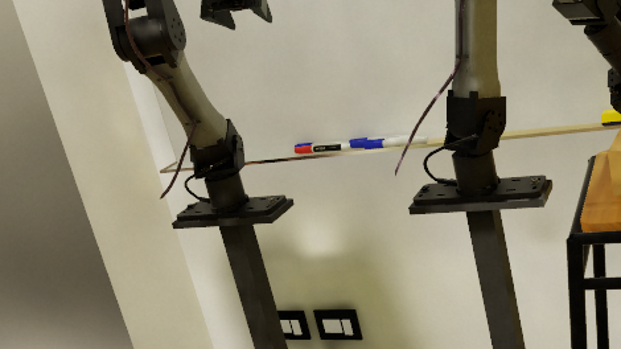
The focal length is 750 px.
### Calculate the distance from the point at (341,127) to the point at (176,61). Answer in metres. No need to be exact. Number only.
0.6

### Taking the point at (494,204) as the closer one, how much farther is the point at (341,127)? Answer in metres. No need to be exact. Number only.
0.6

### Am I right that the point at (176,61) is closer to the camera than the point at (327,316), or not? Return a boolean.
true

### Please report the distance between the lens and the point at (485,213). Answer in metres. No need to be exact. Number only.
1.1

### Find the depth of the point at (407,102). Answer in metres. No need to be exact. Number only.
1.6

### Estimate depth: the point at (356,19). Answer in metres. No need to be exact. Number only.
1.5

